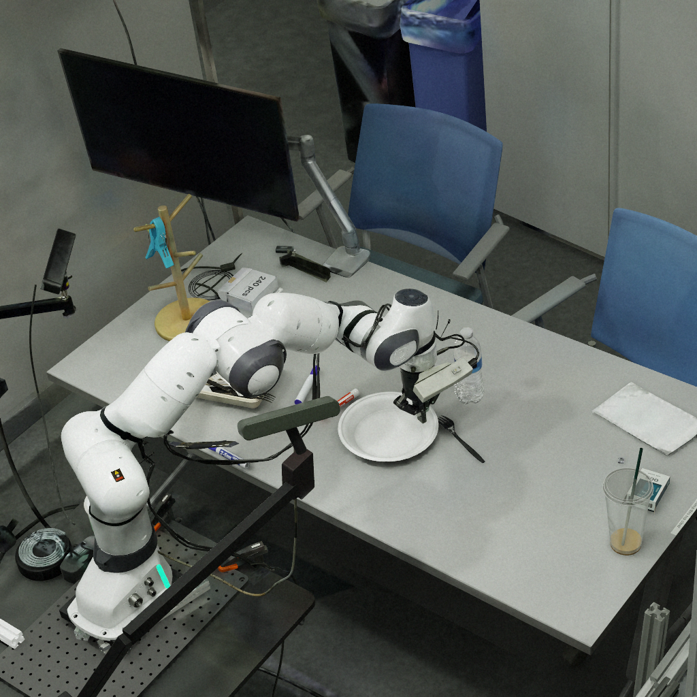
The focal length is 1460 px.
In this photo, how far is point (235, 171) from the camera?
3.656 meters

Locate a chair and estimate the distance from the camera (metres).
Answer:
[450,194], 4.059 metres

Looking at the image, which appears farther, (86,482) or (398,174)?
(398,174)

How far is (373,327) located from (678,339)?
3.173ft

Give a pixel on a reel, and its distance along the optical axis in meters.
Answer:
(42, 555), 3.053 meters

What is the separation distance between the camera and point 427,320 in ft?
9.891

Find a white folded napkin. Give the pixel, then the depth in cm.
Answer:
(645, 425), 321.3 cm

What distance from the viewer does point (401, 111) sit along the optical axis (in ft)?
13.399

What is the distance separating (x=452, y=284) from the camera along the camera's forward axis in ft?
13.572

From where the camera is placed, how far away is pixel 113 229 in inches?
173.88

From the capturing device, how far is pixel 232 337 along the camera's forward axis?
2699 mm

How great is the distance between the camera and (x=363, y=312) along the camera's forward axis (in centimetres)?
302.5

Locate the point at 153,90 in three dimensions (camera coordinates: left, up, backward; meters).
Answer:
(0.483, 0.638, -3.606)

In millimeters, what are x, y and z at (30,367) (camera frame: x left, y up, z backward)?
(946, -56, -4329)

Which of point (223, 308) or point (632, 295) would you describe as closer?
point (223, 308)

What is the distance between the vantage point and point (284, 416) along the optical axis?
2.468 metres

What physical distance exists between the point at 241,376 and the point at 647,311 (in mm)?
1360

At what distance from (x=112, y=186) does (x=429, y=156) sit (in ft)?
3.190

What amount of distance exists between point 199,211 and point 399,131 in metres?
0.891

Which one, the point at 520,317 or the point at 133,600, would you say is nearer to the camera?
the point at 133,600

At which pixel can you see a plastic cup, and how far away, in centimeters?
(627, 538), 290.3 centimeters
